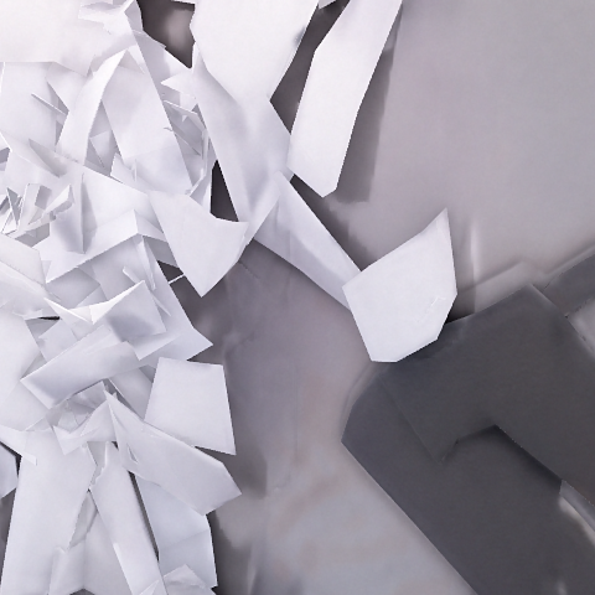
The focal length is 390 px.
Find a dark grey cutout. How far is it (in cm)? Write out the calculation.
Pixel: (517, 502)
Edge pixels: (437, 548), (536, 459)
Apparent size = √((536 - 437)² + (548 - 459)²) = 133 px
Actual size ≈ 9.4 cm
Distance = focal length · actual size / apparent size = 390 · 9.4 / 133 = 27.6 cm
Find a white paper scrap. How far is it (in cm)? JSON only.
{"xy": [413, 312], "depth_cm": 26.3}
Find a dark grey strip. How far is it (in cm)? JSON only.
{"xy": [581, 278], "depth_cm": 26.9}
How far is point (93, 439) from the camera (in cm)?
30.9
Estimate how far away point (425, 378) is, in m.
0.288
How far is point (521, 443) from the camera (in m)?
0.264
